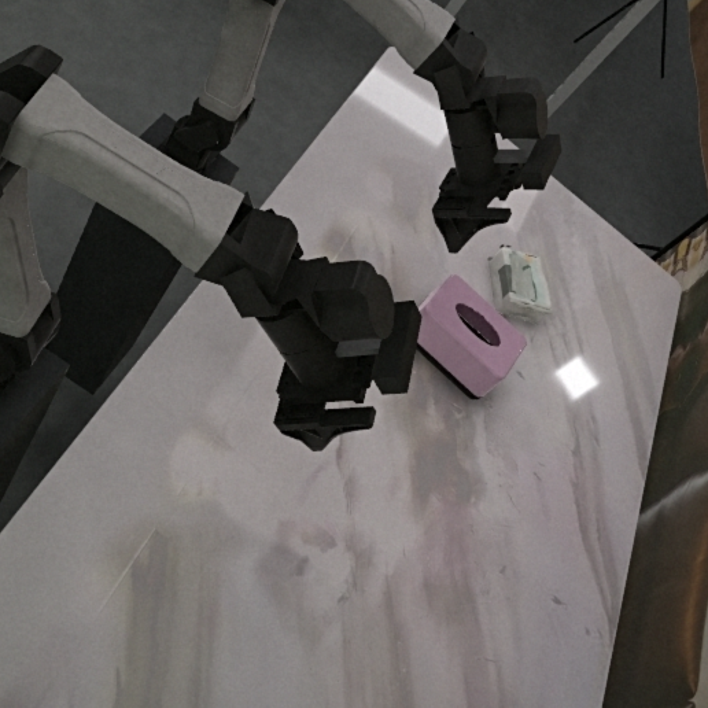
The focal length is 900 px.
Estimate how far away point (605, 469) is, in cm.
145.9
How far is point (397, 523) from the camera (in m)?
1.214
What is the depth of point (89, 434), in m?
1.066
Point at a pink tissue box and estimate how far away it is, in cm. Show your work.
Location: (443, 323)
Edges: (426, 297), (507, 373)
Size in the image = √((507 - 426)² + (373 - 297)²) = 111 px
Real size ≈ 16.6 cm
Depth = focal length · real size / size in the image = 900 · 16.6 / 111 = 134.6 cm
